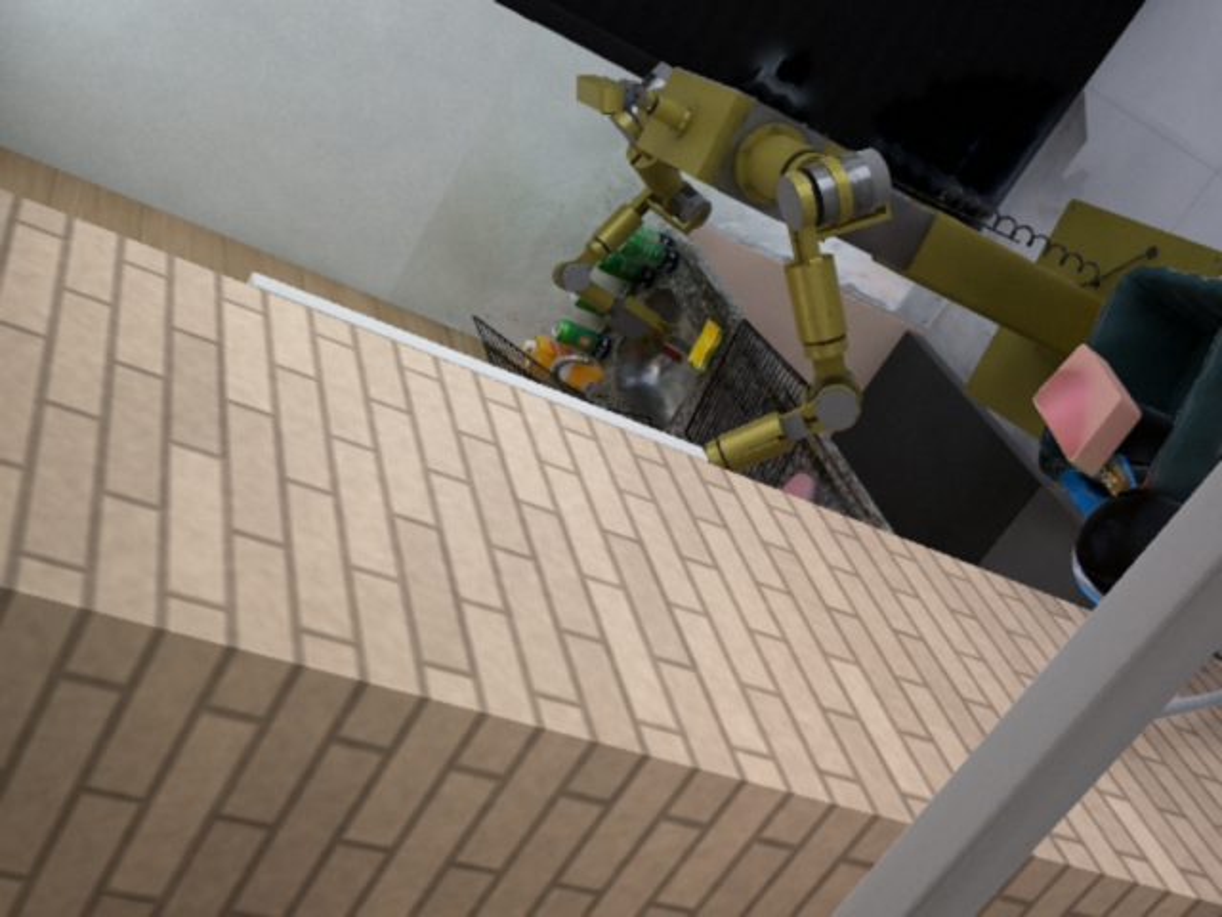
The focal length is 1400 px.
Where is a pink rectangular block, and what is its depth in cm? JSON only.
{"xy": [1085, 417], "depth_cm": 247.7}
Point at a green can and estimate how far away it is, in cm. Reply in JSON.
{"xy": [583, 337], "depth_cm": 357.4}
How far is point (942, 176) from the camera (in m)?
3.74
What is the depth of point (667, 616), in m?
1.62
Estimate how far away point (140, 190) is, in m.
3.20
